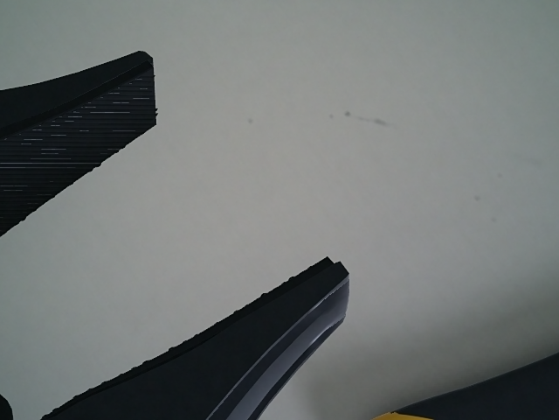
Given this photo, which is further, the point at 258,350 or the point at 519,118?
the point at 519,118

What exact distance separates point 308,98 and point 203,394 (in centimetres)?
34.6

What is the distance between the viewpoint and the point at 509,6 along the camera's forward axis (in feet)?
2.66

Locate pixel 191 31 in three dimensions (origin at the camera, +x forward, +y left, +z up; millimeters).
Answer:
(803, 31, 63)

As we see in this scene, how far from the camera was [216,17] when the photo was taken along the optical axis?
31.72 inches

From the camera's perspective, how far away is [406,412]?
731mm

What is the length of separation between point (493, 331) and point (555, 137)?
7.5 centimetres

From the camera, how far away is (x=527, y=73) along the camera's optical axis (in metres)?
0.80

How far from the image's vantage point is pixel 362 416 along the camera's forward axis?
2.471ft

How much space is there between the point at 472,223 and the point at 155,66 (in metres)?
0.12

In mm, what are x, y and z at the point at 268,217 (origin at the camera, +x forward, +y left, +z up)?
(778, 4, -3)

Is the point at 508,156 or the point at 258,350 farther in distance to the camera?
the point at 508,156

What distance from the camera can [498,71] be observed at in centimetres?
80.0

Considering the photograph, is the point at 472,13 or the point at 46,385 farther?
the point at 472,13

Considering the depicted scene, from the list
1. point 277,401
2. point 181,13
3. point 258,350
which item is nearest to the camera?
point 258,350

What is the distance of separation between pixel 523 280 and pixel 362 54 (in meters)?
0.10

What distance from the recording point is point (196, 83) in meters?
0.80

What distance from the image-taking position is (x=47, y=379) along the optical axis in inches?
29.74

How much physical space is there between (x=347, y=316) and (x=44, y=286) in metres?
0.10

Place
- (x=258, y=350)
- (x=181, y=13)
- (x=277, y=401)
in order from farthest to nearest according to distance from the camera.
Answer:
(x=181, y=13) → (x=277, y=401) → (x=258, y=350)

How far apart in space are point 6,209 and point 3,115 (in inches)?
1.07

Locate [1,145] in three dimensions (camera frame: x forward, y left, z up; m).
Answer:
(0.493, 0.061, 0.014)

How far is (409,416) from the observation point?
730 millimetres
